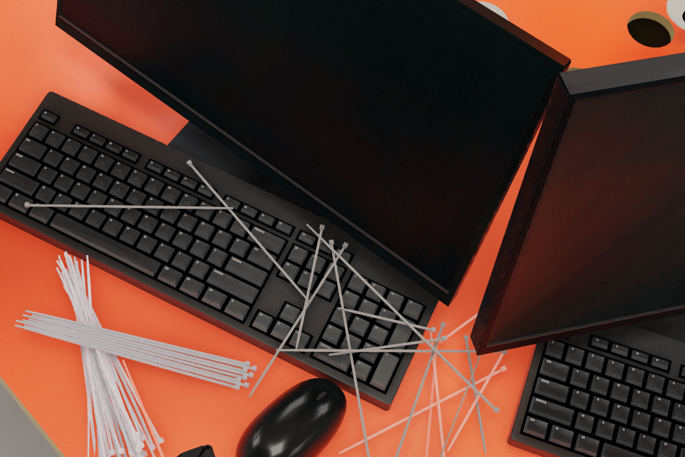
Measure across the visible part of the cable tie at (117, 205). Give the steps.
Real size ≈ 19.4 cm
Edges: (24, 205), (232, 207)
Size in the image = √((232 - 24)² + (207 - 205)²) = 208 px
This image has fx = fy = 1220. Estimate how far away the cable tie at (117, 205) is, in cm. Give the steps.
Depth = focal length · real size / size in the image = 1220 · 19.4 / 208 = 113.8 cm
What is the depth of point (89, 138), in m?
1.18
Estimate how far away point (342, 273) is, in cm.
111.8
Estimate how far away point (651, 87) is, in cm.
75.4
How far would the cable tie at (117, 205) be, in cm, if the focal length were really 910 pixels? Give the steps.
Depth = focal length · real size / size in the image = 910 · 19.4 / 208 = 84.9 cm
